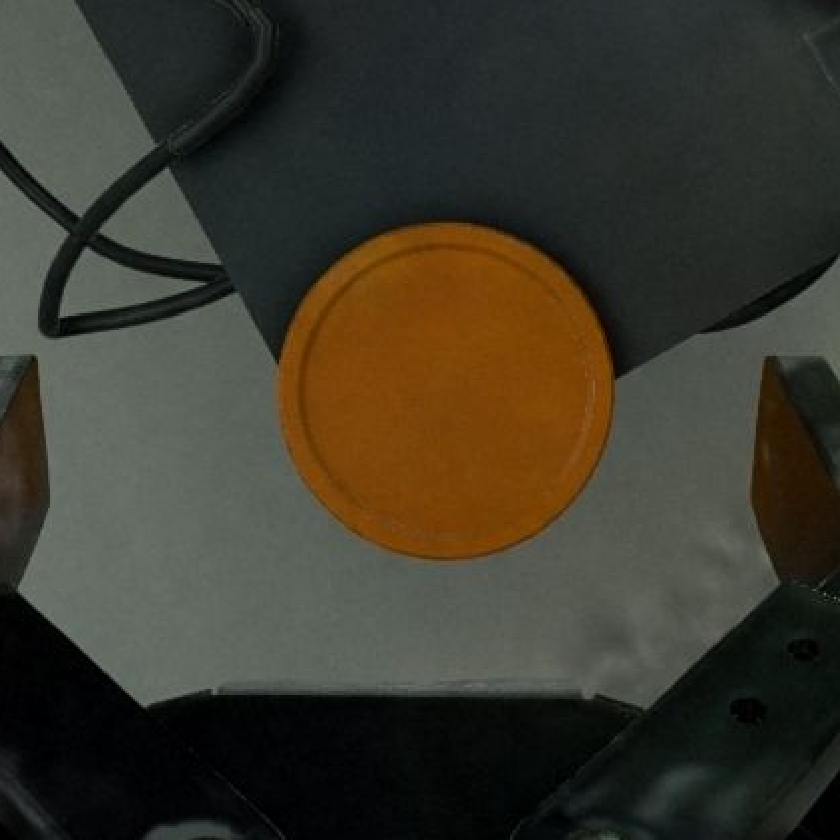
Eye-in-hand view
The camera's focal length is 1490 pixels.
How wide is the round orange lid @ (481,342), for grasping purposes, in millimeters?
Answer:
68mm
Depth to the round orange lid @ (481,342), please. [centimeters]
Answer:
30.3cm
